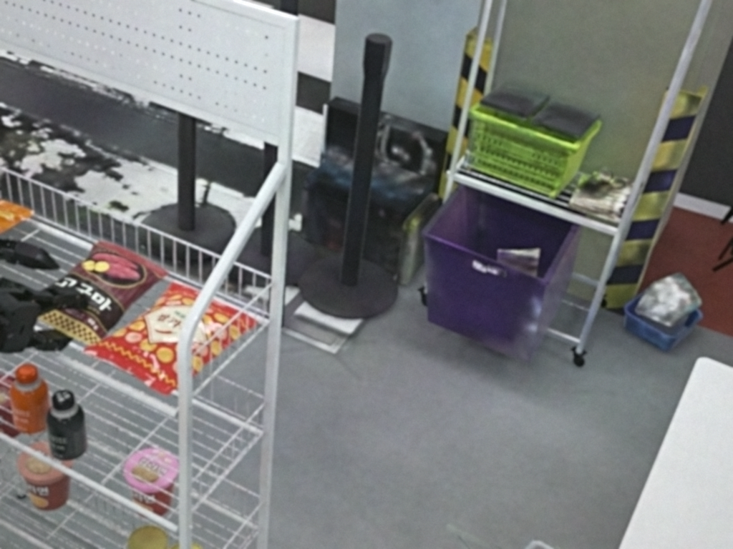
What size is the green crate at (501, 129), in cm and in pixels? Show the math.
Real size ~ 37.0 cm
Edges: (467, 116), (582, 158)
Size in the image = sqrt((582 - 467)**2 + (158 - 116)**2) = 122 px
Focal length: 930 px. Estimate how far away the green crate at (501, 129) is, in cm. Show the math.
Distance = focal length * real size / size in the image = 930 * 37.0 / 122 = 282.0 cm
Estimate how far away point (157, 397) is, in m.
2.558
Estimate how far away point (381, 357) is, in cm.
278.1
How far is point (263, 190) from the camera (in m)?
1.337
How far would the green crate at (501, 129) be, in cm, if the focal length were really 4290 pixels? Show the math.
Distance = focal length * real size / size in the image = 4290 * 37.0 / 122 = 1301.1 cm
